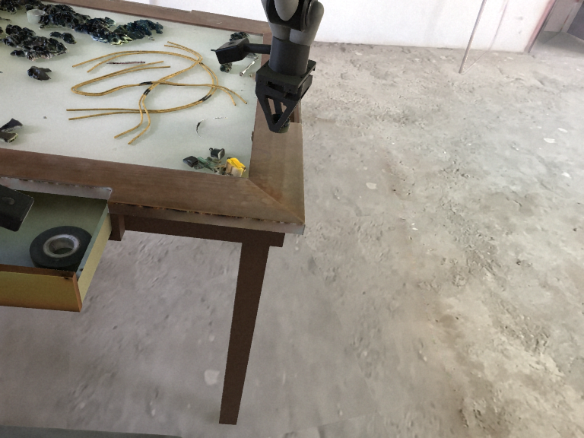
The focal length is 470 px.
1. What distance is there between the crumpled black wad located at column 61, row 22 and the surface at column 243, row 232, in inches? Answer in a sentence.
It's about 27 inches.
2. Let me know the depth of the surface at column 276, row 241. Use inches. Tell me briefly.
Somewhere near 28 inches.
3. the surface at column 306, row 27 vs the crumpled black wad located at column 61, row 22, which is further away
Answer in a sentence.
The crumpled black wad located at column 61, row 22 sits farther back.
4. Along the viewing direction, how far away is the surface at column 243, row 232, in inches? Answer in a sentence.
Its depth is about 28 inches.
